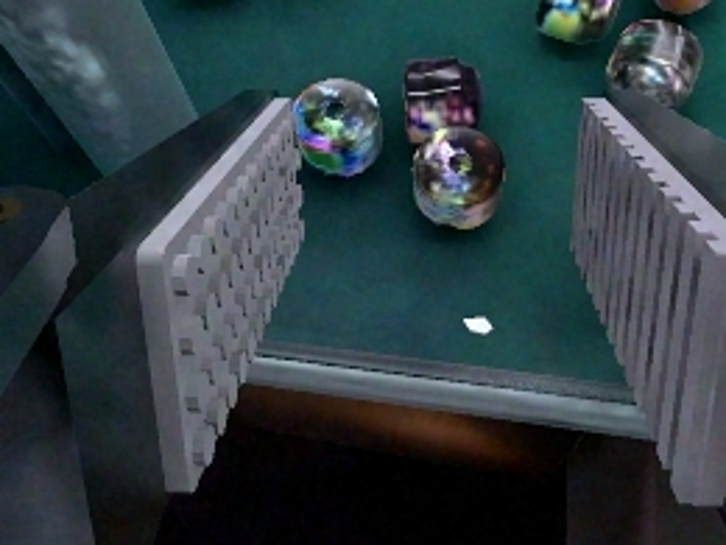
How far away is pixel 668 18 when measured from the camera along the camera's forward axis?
7.31 inches

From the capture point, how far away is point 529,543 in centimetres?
83.6

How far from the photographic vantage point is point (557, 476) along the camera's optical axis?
85.9cm

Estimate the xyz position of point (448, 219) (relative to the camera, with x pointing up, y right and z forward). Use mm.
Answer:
(11, 18, 161)

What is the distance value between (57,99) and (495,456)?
2.262ft

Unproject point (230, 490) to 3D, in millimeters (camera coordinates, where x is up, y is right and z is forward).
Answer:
(-239, -146, 886)

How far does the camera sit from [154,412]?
0.06 m

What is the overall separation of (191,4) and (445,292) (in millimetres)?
104

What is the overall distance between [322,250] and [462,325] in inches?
1.36

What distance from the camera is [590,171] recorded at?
95 mm

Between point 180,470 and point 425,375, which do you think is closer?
point 180,470

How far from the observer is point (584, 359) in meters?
0.15

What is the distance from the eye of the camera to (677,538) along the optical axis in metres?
0.47

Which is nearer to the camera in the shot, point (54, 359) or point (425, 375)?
point (54, 359)

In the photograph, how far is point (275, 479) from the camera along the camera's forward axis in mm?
886

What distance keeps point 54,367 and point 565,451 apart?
67.9 centimetres
